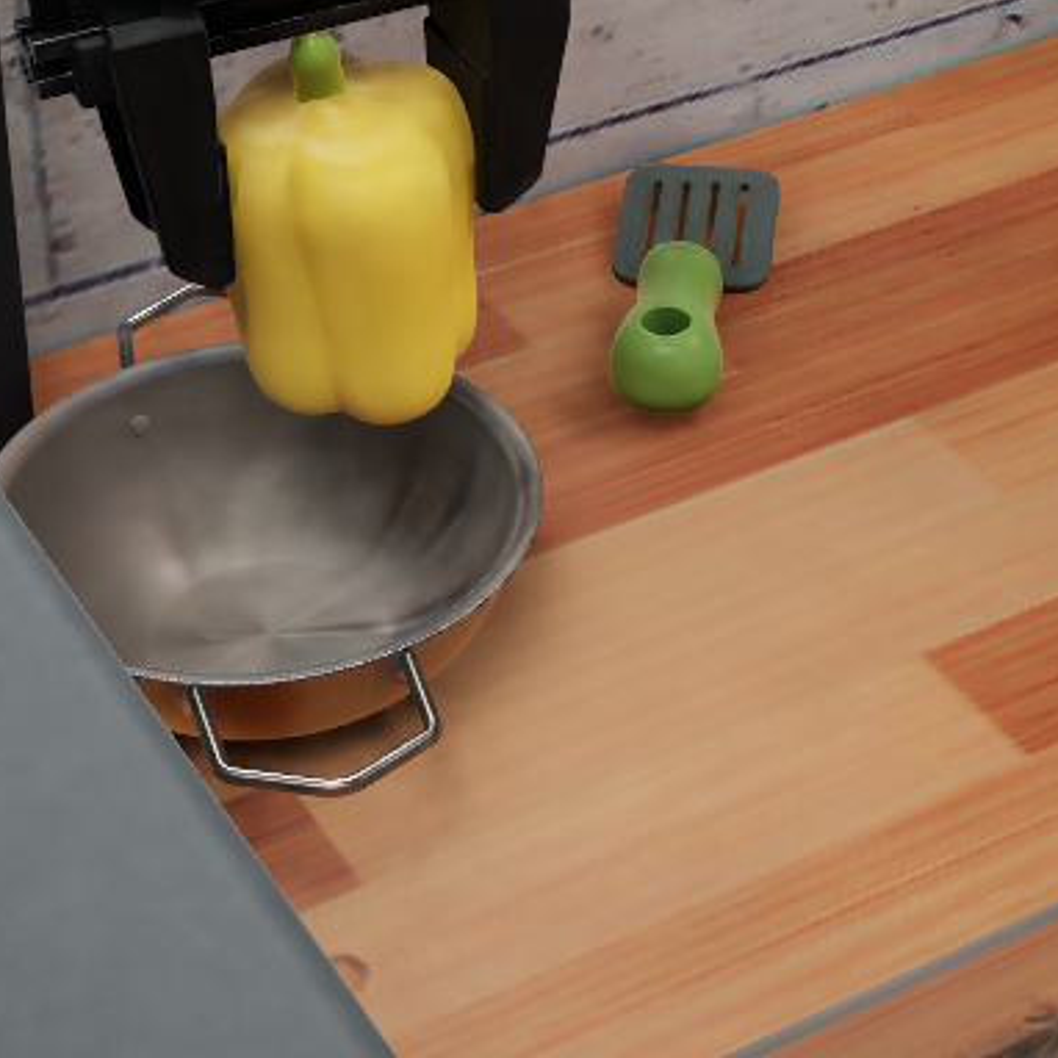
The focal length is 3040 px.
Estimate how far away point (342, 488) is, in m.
0.568
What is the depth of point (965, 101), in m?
0.702
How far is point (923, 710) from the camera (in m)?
0.521
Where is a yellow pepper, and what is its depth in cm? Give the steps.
Position in the image: (383, 209)
Opposite edges: (341, 52), (359, 417)
Size in the image = √((359 - 341)² + (417 - 52)²) = 365 px
Actual size ≈ 6.2 cm
Distance from the camera = focal length × actual size / size in the image = 3040 × 6.2 / 365 = 51.6 cm
